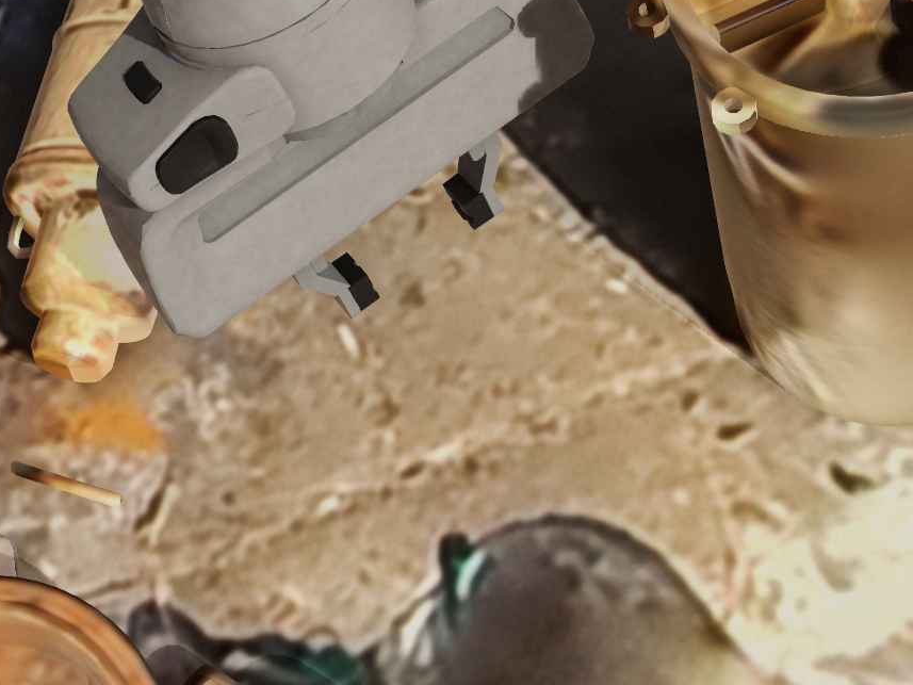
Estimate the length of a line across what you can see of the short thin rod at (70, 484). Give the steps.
Actual span ≈ 4.9 cm
Endpoints: (14, 467), (121, 501)
Span in the image = √((121 − 14)² + (501 − 467)²) = 112 px
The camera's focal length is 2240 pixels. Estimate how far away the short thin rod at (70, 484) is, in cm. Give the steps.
Distance = focal length × actual span ÷ span in the image = 2240 × 4.9 ÷ 112 = 98.0 cm
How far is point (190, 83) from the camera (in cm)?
78.8
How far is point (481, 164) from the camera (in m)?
0.893
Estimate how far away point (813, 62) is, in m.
0.776
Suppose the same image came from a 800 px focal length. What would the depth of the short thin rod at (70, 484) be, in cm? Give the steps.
Distance = focal length × actual span ÷ span in the image = 800 × 4.9 ÷ 112 = 35.0 cm
